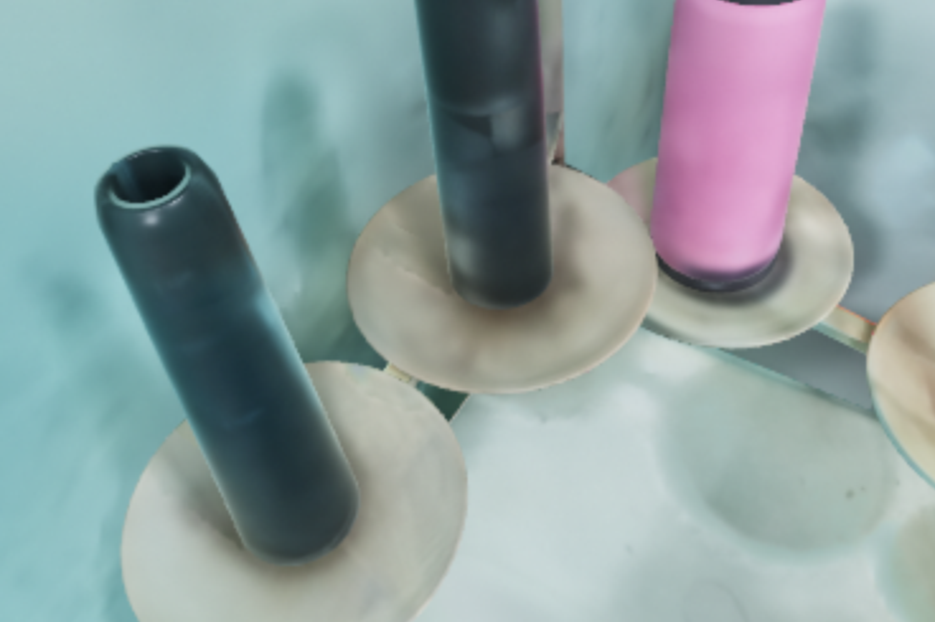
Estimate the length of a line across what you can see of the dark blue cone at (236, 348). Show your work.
Physical size: about 3.5 cm
Edge pixels: (168, 380), (284, 327)
Size in pixels = sqrt((284 - 168)^2 + (380 - 327)^2) = 128 px
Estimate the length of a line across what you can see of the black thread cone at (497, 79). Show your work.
Physical size: about 3.9 cm
Edge pixels: (424, 84), (543, 77)
Size in pixels = sqrt((543 - 424)^2 + (84 - 77)^2) = 119 px
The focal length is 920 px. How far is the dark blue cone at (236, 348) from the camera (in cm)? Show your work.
Depth = focal length * physical size / size in pixels = 920 * 3.5 / 128 = 25.2 cm
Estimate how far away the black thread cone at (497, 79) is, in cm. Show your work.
Depth = focal length * physical size / size in pixels = 920 * 3.9 / 119 = 30.2 cm
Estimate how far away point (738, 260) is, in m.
0.405
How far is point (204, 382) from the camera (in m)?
0.257
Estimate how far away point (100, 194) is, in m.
0.223
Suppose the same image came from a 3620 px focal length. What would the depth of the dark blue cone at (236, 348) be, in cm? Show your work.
Depth = focal length * physical size / size in pixels = 3620 * 3.5 / 128 = 99.0 cm
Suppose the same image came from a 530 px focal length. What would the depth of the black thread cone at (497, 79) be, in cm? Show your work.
Depth = focal length * physical size / size in pixels = 530 * 3.9 / 119 = 17.4 cm
